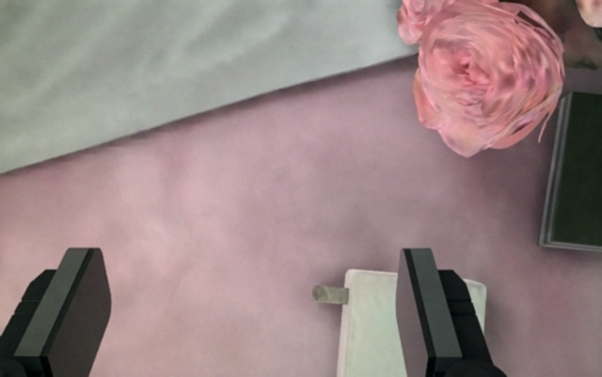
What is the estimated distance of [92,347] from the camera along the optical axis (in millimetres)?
151

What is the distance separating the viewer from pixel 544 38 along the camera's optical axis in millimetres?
224

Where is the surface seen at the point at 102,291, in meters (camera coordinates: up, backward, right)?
(-0.025, -0.159, -0.049)

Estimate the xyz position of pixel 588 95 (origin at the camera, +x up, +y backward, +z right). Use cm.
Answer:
(3.9, -27.4, 12.1)

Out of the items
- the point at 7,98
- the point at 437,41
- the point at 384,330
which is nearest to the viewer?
the point at 437,41

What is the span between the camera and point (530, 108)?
0.215m

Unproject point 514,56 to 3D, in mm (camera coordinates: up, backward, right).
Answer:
(42, -208, 69)

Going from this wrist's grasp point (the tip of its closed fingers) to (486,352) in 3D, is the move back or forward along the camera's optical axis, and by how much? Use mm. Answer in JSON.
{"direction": "back", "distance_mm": 32}

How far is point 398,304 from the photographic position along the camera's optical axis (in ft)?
0.529

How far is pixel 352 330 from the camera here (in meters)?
0.243

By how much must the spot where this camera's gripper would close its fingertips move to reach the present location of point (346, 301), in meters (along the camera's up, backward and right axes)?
(-0.023, -0.089, 0.030)

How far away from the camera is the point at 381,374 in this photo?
241mm

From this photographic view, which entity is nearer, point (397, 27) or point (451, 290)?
point (451, 290)

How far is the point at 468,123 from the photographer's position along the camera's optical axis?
0.753 ft

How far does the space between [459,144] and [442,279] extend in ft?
0.284

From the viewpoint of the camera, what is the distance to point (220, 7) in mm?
282

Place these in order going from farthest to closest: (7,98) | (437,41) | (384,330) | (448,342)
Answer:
1. (7,98)
2. (384,330)
3. (437,41)
4. (448,342)

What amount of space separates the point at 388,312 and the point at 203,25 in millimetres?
143

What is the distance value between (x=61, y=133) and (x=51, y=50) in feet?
0.122

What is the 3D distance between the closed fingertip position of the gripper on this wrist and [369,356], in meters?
0.097

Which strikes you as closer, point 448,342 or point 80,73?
point 448,342

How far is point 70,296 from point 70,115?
0.153 meters

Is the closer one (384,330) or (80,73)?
(384,330)

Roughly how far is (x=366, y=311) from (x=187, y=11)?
0.149 metres

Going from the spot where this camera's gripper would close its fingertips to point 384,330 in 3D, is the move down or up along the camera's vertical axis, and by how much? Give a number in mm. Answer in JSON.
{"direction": "down", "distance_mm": 32}

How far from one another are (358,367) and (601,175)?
12.8cm

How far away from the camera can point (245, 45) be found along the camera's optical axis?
27.6cm
